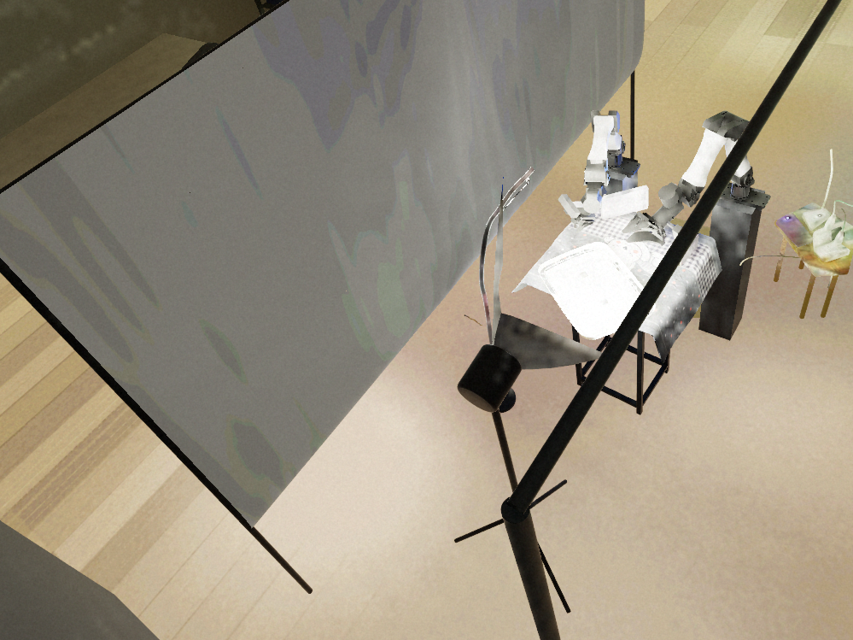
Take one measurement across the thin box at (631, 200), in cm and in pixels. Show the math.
Actual span ≈ 17.8 cm
Edge pixels: (601, 208), (648, 196)
Apparent span = √((648 − 601)² + (208 − 196)²) = 49 px
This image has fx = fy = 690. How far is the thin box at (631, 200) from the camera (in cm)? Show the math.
Distance = focal length × actual span / apparent span = 690 × 17.8 / 49 = 250.7 cm
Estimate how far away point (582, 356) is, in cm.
215.9
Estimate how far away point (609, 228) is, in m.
2.55
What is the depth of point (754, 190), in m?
2.55
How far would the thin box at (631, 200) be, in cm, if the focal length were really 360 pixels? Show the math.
Distance = focal length × actual span / apparent span = 360 × 17.8 / 49 = 130.8 cm
